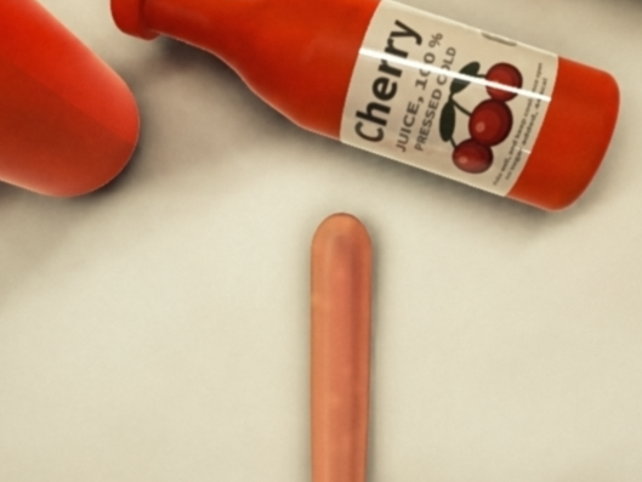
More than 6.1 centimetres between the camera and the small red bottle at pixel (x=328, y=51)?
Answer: Yes.
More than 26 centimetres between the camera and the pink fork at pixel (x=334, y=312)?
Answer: No.
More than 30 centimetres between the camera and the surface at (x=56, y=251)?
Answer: No.
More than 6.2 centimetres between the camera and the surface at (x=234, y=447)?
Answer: Yes.
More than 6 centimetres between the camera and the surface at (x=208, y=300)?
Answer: Yes.
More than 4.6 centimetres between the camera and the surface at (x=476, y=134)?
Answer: Yes.
